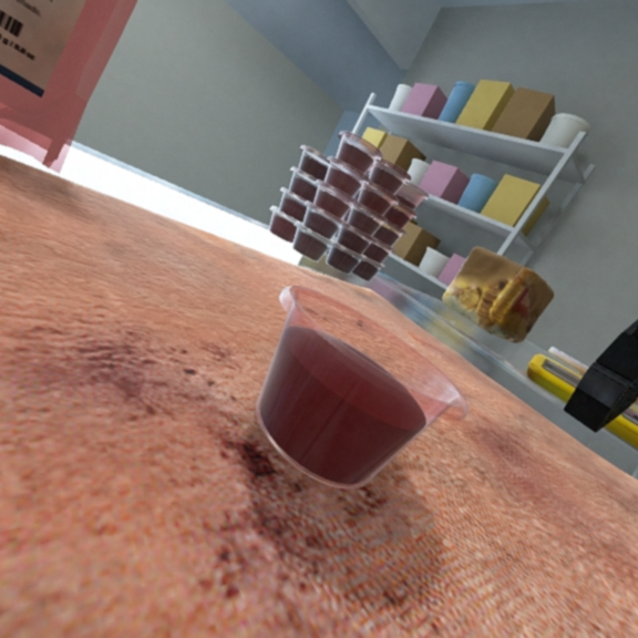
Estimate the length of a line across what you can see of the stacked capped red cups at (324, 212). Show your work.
Physical size: about 13.7 cm
Opposite edges: (289, 189), (388, 255)
Apparent size = sqrt((388 - 289)^2 + (255 - 189)^2) = 119 px
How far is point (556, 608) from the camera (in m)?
0.070
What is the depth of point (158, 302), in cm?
10.4
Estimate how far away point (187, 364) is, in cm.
8.4
